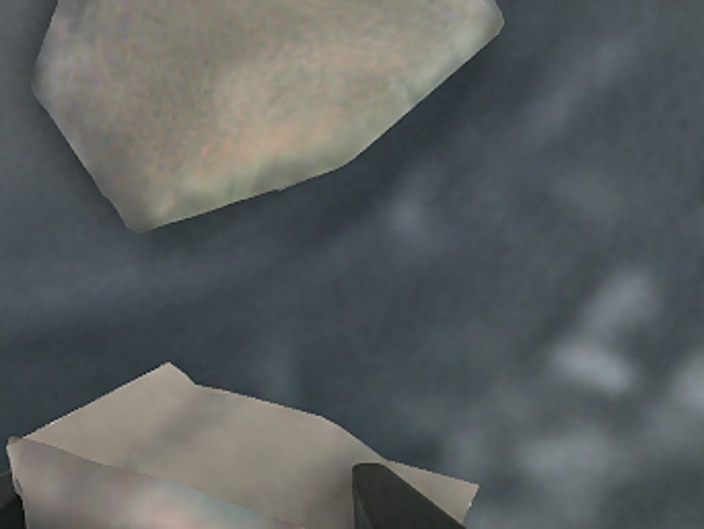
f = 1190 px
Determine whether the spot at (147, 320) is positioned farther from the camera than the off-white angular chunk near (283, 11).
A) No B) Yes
B

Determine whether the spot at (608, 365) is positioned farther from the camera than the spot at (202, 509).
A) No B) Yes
B

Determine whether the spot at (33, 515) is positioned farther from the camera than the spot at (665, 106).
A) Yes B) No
B

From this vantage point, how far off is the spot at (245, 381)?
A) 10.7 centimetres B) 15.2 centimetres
B

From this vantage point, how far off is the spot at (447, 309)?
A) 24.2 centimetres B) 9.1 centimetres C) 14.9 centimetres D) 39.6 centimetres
C

